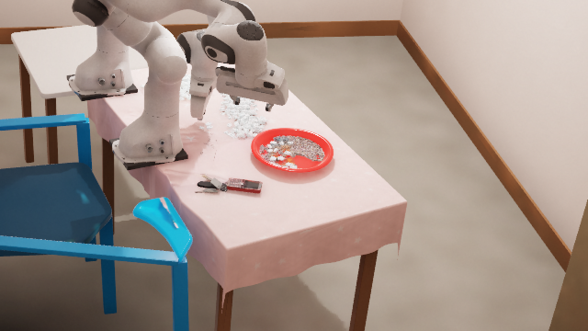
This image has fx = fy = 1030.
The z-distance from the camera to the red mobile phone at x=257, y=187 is 3.16m.
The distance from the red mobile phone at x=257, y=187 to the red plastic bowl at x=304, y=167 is 0.21m.
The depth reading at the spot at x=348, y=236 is 3.15m.
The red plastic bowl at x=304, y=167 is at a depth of 3.30m.
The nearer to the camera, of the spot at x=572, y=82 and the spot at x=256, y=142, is the spot at x=256, y=142.
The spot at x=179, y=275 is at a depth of 2.97m.
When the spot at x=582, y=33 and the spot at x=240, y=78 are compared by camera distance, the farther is the spot at x=582, y=33.
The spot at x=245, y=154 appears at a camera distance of 3.34m.
